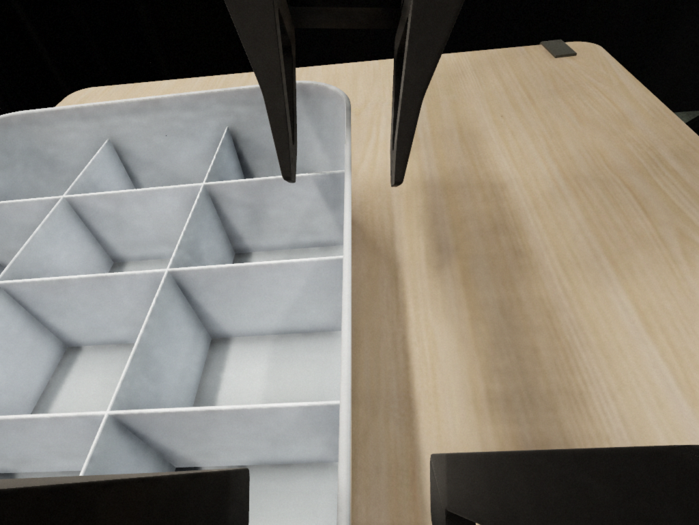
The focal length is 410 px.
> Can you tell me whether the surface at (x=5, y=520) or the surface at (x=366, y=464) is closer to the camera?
the surface at (x=5, y=520)
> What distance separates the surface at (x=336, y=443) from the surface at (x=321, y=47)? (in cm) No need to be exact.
119 cm
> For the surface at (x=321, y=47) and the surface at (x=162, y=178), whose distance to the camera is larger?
the surface at (x=321, y=47)
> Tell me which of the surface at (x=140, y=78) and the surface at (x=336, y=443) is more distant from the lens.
the surface at (x=140, y=78)
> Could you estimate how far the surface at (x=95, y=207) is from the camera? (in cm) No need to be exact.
23 cm
